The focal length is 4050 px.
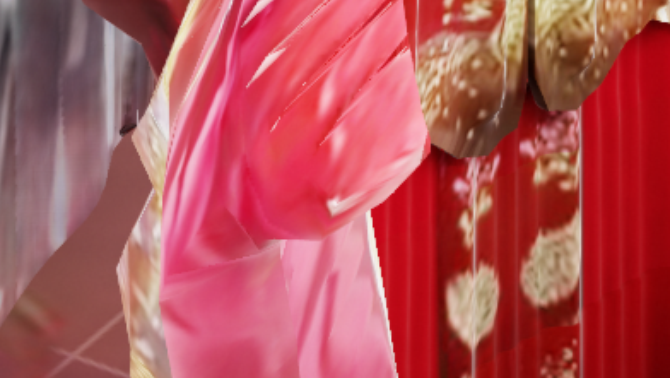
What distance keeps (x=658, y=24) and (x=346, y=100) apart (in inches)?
25.77

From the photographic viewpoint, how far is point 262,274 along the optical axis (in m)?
2.015

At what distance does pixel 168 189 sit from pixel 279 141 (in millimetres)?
76

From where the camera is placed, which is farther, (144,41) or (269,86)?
(144,41)

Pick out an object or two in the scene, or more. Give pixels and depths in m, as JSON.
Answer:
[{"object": "pink red satin skirt", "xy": [257, 242], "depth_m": 1.979}]

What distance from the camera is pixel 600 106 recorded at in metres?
2.575

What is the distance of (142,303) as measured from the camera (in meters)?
2.179

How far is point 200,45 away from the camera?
2028 mm

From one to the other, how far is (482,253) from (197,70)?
0.568 m

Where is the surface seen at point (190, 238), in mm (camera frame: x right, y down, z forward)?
(-71, 24, 1990)

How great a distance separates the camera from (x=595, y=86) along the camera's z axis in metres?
2.530

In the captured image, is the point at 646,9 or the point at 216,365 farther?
the point at 646,9

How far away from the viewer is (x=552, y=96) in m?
2.504

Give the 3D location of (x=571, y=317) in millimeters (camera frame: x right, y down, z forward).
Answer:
(153, 83, 2624)

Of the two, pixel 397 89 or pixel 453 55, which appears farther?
pixel 453 55

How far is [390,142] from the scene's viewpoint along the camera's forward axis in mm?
1947

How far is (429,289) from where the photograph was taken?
2.523 meters

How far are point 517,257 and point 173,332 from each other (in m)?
0.576
